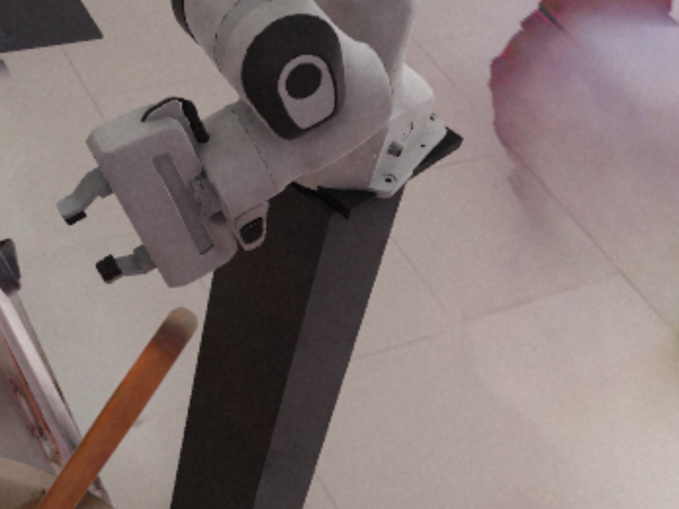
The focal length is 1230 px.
(1) If you measured straight from pixel (226, 169) to the brown wooden spatula at (128, 402) with a ruler, what would you get in centimetres? Digits only.
Solution: 32.4
(2) If you measured straight from pixel (216, 130) to pixel (116, 186) with a ruler, what would you get in centimetres? Digits only.
Solution: 10.0
(3) If you measured straight from pixel (257, 277) to pixel (269, 114) with a ruler, what would you get in centimetres? Digits only.
Solution: 45.7
(4) If you measured straight from pixel (114, 404) to pixel (45, 498) with a ruler, what would you get in centimetres? Digits only.
Solution: 6.9
(5) Range to the brown wooden spatula at (128, 402) in centimetres? Digits only.
Solution: 73.7
